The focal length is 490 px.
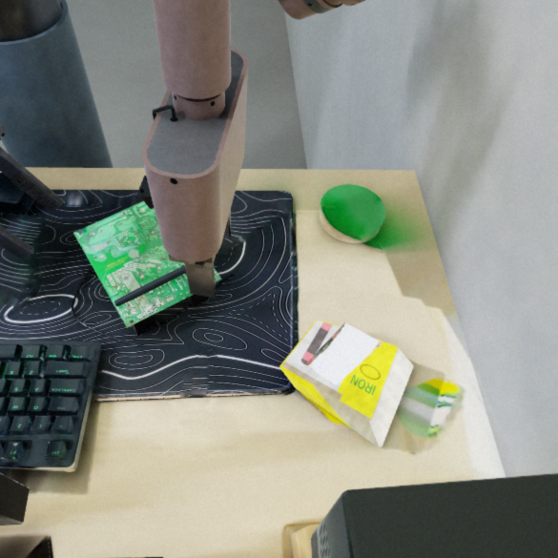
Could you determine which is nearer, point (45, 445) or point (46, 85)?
point (45, 445)

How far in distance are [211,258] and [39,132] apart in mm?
602

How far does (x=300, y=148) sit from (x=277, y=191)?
1240 mm

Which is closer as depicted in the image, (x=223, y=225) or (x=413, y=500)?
(x=413, y=500)

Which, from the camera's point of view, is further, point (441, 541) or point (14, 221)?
point (14, 221)

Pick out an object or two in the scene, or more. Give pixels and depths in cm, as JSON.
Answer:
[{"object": "green disc", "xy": [340, 217], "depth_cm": 65.2}, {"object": "yellow carton", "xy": [331, 376], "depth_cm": 49.4}]

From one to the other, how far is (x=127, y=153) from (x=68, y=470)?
152.5 centimetres

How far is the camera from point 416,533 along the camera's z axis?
0.777 feet

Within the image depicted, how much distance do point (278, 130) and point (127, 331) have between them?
4.978ft

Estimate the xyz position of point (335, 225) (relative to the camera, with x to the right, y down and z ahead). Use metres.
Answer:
(0.073, -0.068, 0.643)

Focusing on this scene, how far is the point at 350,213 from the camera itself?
65.8 centimetres

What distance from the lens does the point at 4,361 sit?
0.503 meters

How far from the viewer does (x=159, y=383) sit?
1.699 ft

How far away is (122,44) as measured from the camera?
7.108 feet

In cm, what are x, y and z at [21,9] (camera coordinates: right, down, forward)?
(-35.6, -37.2, 71.7)

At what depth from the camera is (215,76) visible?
333 mm

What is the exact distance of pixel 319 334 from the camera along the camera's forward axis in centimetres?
52.2

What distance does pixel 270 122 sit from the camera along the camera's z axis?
76.65 inches
